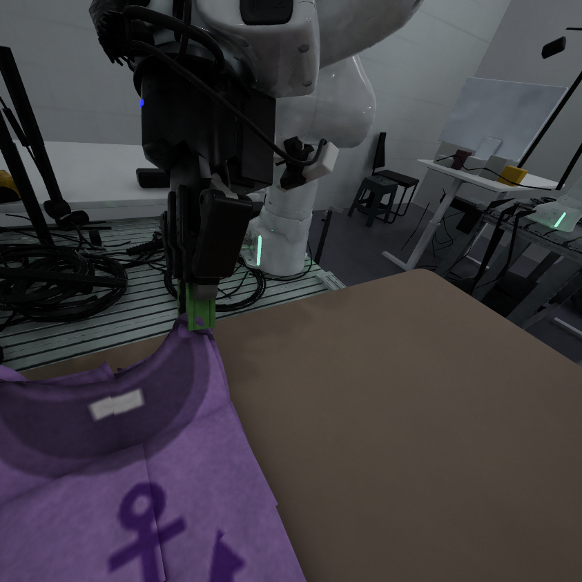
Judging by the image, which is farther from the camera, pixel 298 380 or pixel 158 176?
pixel 158 176

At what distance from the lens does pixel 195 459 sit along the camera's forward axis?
18.0 centimetres

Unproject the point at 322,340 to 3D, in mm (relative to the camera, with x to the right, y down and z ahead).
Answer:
(39, 68, 354)

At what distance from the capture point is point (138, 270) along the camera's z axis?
58.7cm

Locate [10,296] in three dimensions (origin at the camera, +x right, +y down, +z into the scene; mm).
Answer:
(-454, 10, 394)

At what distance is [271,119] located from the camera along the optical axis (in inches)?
8.29

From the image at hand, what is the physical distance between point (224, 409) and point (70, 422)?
10.5 cm

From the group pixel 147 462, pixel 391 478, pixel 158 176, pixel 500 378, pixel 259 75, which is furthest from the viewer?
pixel 158 176

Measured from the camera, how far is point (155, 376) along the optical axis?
18.6 centimetres

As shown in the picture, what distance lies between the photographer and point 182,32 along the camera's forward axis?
0.138m

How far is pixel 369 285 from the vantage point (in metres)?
0.486

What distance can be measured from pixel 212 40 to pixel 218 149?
5.1cm

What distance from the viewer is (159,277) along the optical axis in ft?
1.909

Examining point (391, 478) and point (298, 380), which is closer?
point (391, 478)

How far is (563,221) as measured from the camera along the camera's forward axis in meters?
1.459

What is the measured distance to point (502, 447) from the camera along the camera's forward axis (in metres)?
0.286

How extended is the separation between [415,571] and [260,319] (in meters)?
0.271

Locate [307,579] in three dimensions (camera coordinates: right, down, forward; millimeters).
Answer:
(10, 197, 173)

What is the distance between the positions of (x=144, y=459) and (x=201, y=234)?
0.157 m

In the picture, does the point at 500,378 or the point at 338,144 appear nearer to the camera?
the point at 500,378

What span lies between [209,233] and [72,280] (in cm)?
42.5

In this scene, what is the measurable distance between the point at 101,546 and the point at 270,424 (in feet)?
0.476

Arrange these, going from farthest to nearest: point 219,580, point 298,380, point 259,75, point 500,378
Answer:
point 500,378
point 298,380
point 259,75
point 219,580
